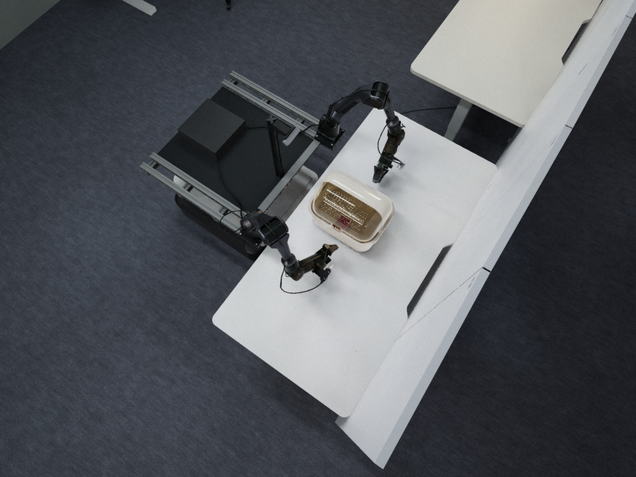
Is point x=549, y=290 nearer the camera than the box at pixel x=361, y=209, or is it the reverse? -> the box at pixel x=361, y=209
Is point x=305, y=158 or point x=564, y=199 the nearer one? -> point x=305, y=158
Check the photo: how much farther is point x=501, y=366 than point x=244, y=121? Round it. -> 0.4 meters
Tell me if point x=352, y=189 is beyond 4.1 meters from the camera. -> no
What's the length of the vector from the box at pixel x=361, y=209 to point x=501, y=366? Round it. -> 1.4 meters
